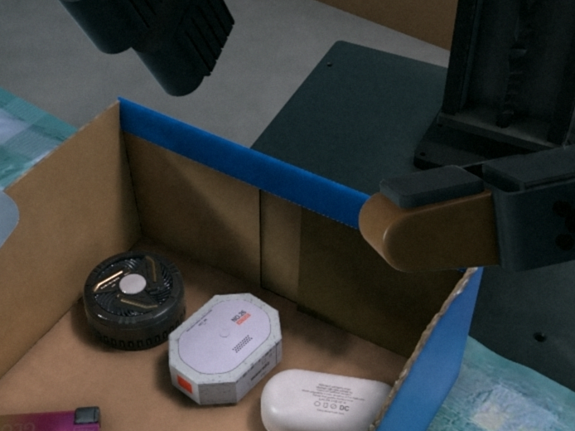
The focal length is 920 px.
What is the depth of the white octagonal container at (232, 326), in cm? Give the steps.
Real size ≈ 7.1 cm
Edges: (180, 390), (269, 305)
Size in the image = √((269 - 180)² + (390 - 305)²) = 123 px
Distance = focal length · real size / size in the image = 920 · 7.1 / 123 = 53.1 cm
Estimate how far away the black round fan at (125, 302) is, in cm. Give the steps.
Real size ≈ 5.9 cm
Edges: (85, 310), (184, 291)
Size in the image = √((184 - 85)² + (310 - 291)²) = 101 px
Distance = focal length · real size / size in the image = 920 · 5.9 / 101 = 53.7 cm
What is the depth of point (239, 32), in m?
2.03
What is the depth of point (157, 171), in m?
0.56
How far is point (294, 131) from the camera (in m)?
1.12
